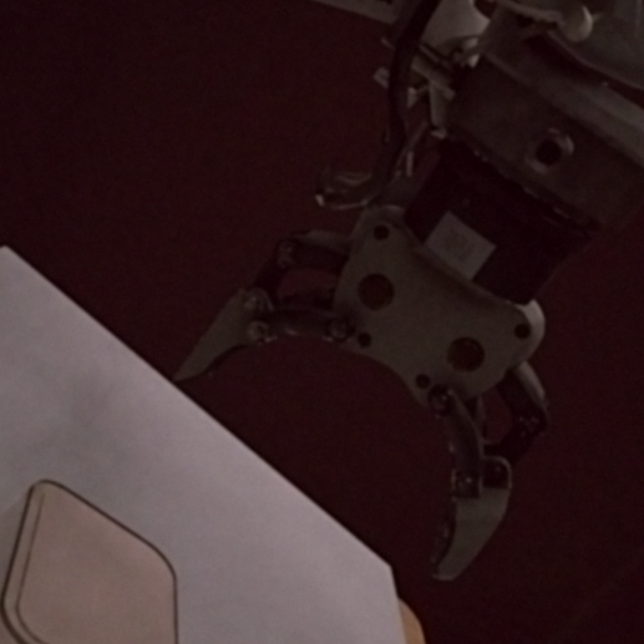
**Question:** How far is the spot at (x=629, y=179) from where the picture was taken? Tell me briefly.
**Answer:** Estimated at 295 mm.

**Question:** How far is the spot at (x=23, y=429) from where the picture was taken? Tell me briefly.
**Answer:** Estimated at 595 mm.

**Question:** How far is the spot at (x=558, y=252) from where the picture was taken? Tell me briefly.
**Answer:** Estimated at 314 mm.

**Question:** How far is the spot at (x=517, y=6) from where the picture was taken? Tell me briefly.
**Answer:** Estimated at 238 mm.

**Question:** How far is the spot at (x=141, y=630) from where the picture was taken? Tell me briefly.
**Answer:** Estimated at 399 mm.

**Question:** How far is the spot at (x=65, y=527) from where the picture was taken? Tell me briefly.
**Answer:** Estimated at 422 mm.

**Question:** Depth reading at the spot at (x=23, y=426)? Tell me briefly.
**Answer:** Maybe 598 mm.

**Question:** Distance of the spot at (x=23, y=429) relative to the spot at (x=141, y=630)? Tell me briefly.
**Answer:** 238 mm or so.

